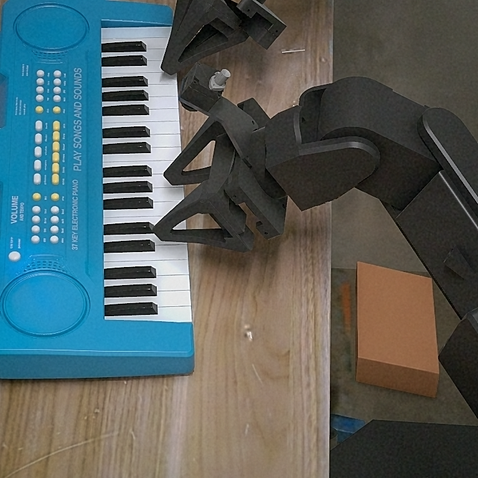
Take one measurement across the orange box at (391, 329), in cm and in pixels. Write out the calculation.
Real span ≈ 12.1 cm
Edge pixels: (355, 330), (435, 329)
Span in pixels = √((435 − 355)² + (330 − 329)²) = 80 px
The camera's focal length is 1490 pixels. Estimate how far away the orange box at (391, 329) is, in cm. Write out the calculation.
Distance = focal length × real span ÷ span in pixels = 1490 × 12.1 ÷ 80 = 225.4 cm
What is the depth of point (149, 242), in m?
1.200
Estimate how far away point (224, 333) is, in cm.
117.7
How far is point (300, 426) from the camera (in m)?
1.114
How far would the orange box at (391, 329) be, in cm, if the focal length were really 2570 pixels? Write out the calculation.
Distance = focal length × real span ÷ span in pixels = 2570 × 12.1 ÷ 80 = 388.7 cm
